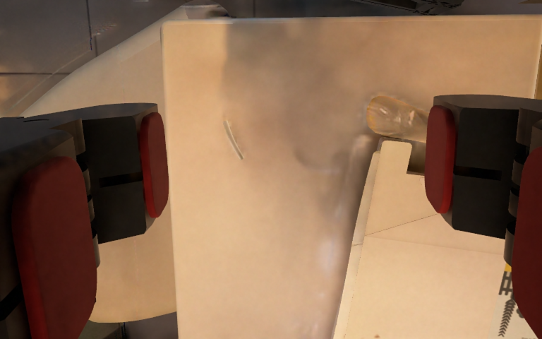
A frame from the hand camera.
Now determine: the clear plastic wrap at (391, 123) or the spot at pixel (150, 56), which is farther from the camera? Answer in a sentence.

Of the clear plastic wrap at (391, 123) and the spot at pixel (150, 56), the one farther from the camera is the spot at pixel (150, 56).

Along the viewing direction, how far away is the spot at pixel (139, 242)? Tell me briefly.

The camera depth at the spot at pixel (139, 242) is 684mm.

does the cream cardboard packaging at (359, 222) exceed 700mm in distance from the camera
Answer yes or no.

no

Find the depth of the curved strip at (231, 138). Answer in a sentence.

From the viewpoint of this photo, the curved strip at (231, 138) is 343mm away.

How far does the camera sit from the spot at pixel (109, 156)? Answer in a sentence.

Along the camera's viewing axis, the spot at pixel (109, 156) is 129mm out.

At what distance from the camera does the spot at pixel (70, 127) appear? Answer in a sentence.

The spot at pixel (70, 127) appears at a camera distance of 107mm.

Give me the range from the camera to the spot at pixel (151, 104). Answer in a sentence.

The photo places the spot at pixel (151, 104) at a depth of 163mm.

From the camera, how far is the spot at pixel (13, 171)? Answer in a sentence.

From the viewpoint of this photo, the spot at pixel (13, 171) is 68mm away.

